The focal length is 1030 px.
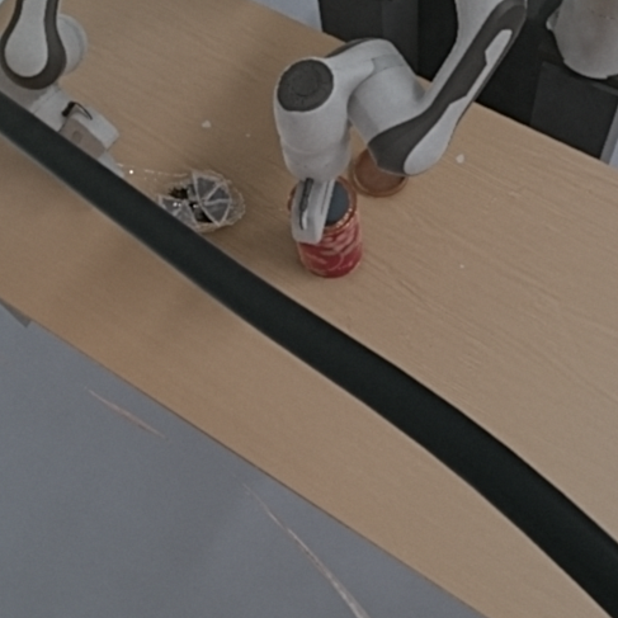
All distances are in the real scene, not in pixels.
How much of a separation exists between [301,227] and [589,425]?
531mm

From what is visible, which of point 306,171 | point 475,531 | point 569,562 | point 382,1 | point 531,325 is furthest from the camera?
point 382,1

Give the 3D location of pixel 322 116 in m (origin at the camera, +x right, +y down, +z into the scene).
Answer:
(0.017, -0.227, 1.203)

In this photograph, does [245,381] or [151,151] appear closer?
[245,381]

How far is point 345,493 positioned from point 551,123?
80.4 cm

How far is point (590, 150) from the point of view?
1.898 meters

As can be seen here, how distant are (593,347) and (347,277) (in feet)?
1.262

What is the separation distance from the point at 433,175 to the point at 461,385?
0.354m

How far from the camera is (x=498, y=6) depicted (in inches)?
43.88

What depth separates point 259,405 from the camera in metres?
1.583

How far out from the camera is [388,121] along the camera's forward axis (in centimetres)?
121.0

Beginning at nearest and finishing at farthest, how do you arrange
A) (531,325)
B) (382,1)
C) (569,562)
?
(569,562)
(531,325)
(382,1)

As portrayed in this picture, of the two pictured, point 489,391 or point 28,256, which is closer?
point 489,391

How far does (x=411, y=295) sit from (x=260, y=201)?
0.979ft

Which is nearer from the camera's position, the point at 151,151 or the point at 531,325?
the point at 531,325

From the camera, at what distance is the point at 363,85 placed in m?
1.230

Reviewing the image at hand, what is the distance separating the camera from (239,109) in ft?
5.802

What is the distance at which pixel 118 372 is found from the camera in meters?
1.623

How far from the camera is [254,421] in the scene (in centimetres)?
157.5

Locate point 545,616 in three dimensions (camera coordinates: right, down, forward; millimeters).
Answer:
(319, 416, 1445)

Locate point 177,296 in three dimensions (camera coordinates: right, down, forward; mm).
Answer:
(-214, -20, 1659)

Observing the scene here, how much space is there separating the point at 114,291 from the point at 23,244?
0.190m

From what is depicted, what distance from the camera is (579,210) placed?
64.73 inches
